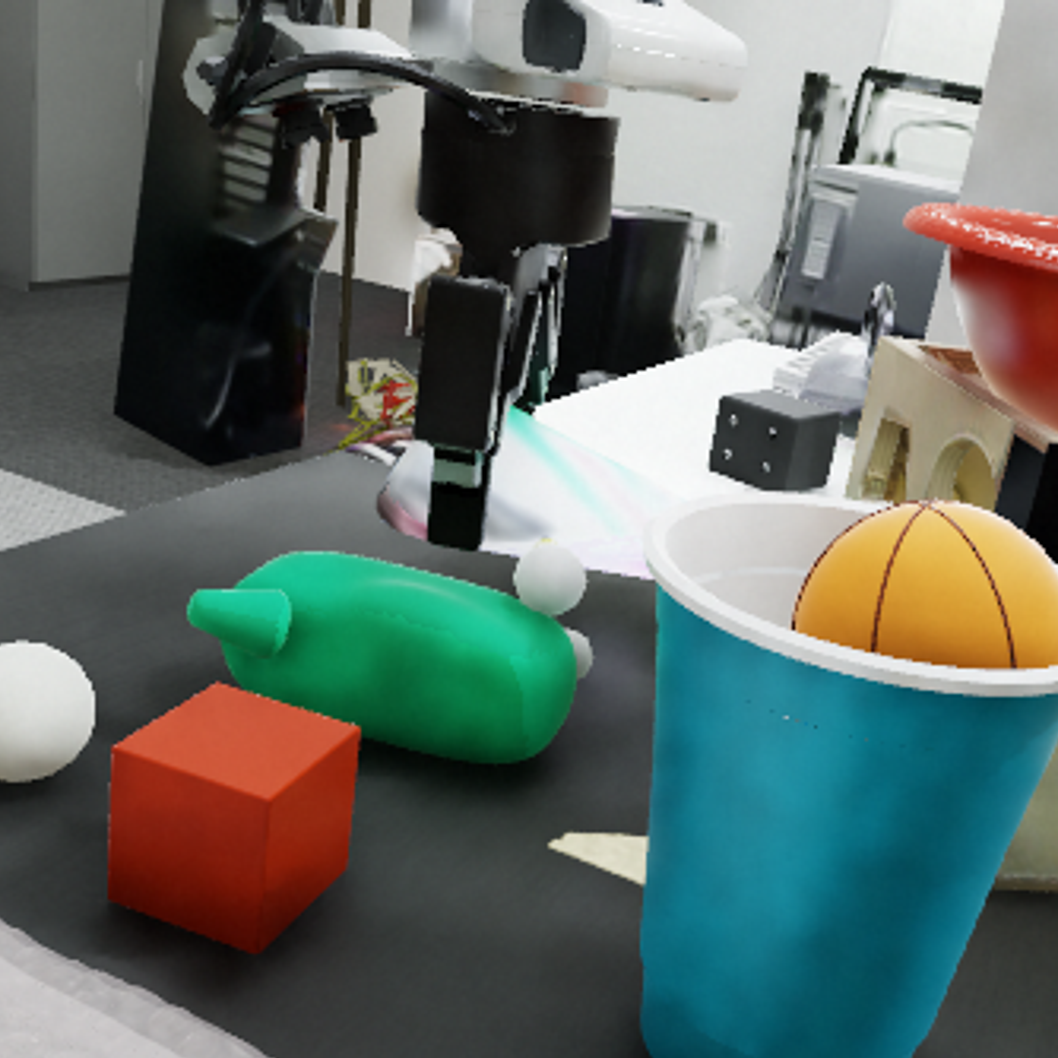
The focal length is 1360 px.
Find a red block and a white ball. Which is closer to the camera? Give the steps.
Red block: at (235, 853), depth ≈ 32.1 cm
White ball: at (11, 720), depth ≈ 36.3 cm
Compare the depths: 32.1 < 36.3
Closer: red block
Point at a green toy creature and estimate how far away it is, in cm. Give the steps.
Pixel: (457, 695)
Edges: (230, 668), (588, 645)
Span in pixels = sqrt((588 - 230)^2 + (668 - 645)^2) = 359 px
Actual span ≈ 11.5 cm
Distance from the camera = focal length * actual span / span in pixels = 1360 * 11.5 / 359 = 43.6 cm
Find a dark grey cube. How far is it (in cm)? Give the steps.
Pixel: (752, 435)
Edges: (713, 428), (832, 454)
Span in pixels = sqrt((832 - 713)^2 + (454 - 428)^2) = 122 px
Actual span ≈ 9.8 cm
Distance from the camera = focal length * actual span / span in pixels = 1360 * 9.8 / 122 = 109.2 cm
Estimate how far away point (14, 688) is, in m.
0.365
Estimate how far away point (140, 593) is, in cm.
51.6
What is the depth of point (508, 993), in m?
0.331
